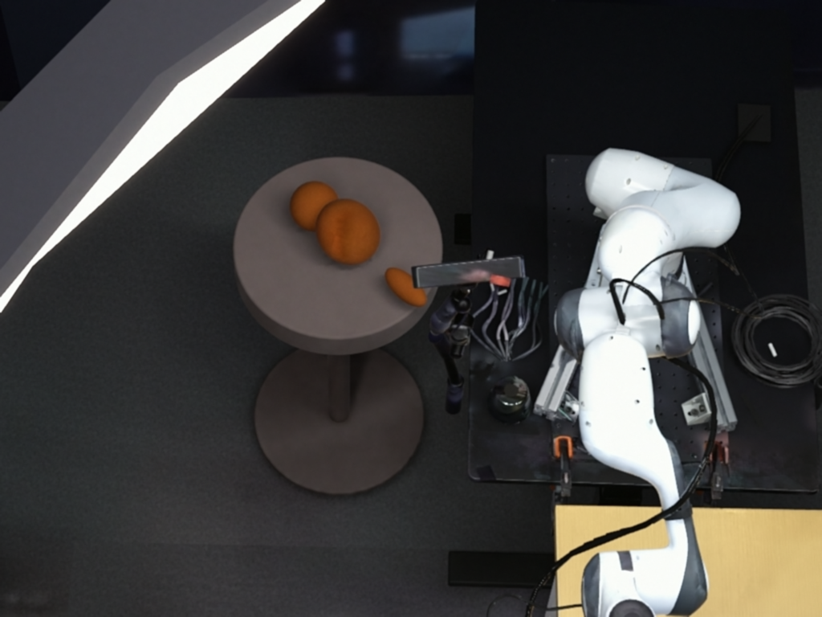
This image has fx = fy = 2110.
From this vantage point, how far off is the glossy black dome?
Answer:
11.8 feet.
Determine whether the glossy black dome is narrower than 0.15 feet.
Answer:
No.
